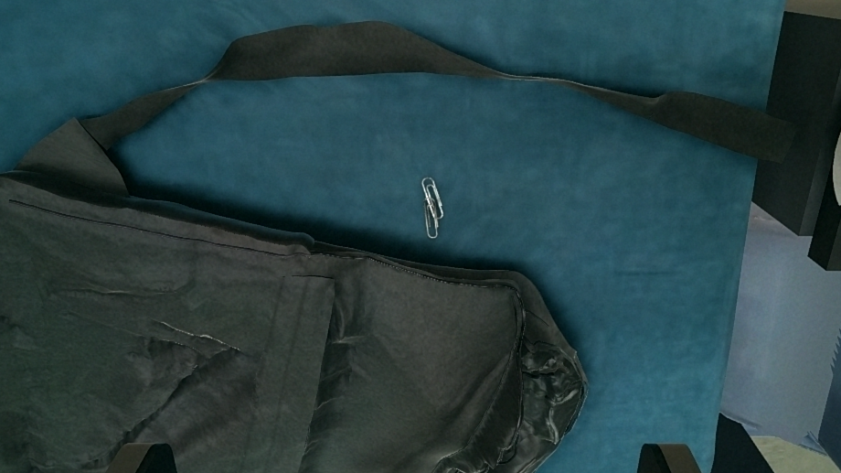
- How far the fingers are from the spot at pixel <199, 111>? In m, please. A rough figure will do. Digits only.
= 0.33
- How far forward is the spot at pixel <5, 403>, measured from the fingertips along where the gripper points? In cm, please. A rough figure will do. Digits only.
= 24
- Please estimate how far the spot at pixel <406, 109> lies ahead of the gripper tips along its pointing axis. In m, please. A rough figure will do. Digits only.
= 0.30
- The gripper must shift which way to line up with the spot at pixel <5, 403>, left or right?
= left
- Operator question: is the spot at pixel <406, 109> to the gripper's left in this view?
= Yep
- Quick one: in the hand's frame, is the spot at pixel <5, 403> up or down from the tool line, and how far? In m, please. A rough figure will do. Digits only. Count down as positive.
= 0.19
